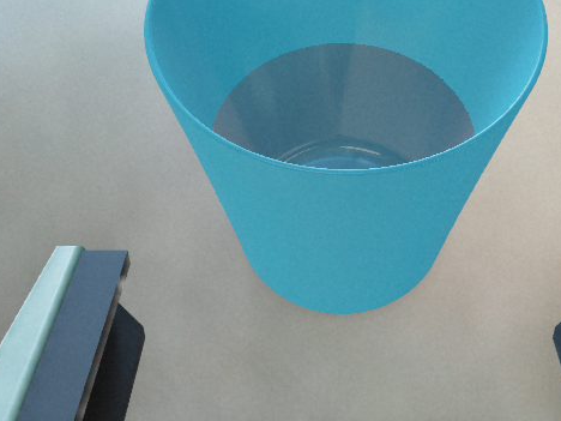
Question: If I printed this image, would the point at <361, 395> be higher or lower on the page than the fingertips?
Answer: The point at <361, 395> is lower in the image.

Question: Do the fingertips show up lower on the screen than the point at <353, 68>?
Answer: Yes.

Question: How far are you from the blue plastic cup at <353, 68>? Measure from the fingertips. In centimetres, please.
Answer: 6.7 cm from the fingertips.

